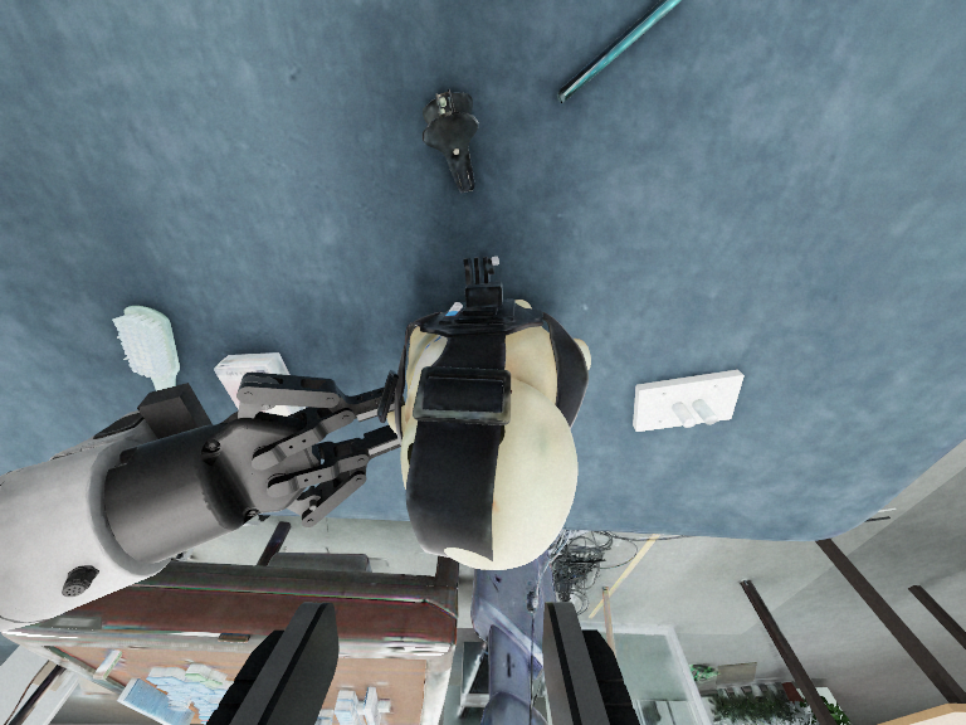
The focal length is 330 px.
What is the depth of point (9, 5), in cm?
18.9
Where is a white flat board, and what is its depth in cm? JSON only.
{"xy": [659, 398], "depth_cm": 33.9}
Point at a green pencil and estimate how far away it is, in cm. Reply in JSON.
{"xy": [625, 39], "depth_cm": 19.2}
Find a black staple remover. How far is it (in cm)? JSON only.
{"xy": [444, 132], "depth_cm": 19.5}
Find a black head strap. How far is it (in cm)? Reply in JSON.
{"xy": [457, 501], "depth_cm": 12.5}
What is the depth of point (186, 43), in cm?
19.8
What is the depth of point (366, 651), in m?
0.751
